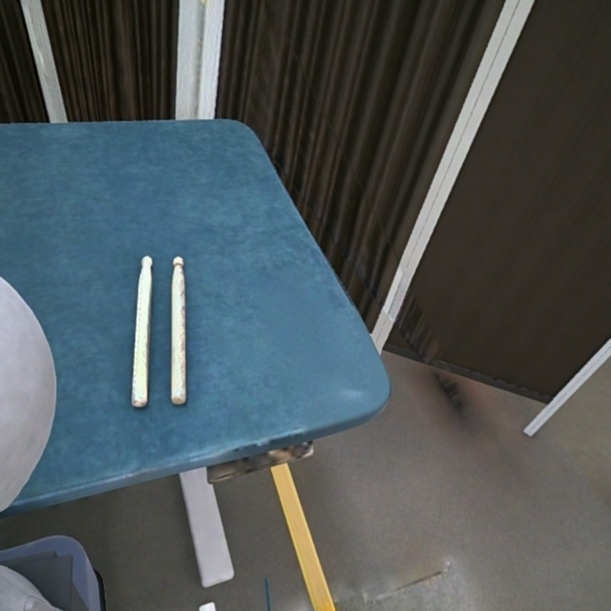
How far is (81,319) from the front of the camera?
2.038 feet

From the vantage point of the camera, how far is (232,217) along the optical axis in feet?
2.655

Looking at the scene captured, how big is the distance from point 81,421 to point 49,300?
0.185 m

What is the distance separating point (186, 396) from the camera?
572 mm

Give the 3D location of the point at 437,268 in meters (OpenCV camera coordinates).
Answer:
(0.324, -0.090, 1.237)

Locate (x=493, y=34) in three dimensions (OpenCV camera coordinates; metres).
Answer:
(0.330, -0.476, 0.889)

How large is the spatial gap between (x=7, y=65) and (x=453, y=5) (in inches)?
40.01

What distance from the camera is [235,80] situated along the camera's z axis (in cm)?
105.9

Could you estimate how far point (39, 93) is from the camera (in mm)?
1306

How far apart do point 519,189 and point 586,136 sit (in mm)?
151

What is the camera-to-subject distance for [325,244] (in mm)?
1277

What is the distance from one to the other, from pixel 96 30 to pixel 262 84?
1.280ft

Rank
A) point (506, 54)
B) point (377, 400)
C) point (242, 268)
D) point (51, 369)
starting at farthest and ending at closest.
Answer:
point (506, 54) > point (242, 268) > point (377, 400) > point (51, 369)

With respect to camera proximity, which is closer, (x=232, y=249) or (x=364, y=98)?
(x=232, y=249)

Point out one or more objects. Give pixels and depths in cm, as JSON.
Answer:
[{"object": "wooden drumstick", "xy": [179, 303], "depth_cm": 64.3}]

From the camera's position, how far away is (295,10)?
3.139 feet

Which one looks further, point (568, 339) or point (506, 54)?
point (568, 339)

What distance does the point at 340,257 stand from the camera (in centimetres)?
129.6
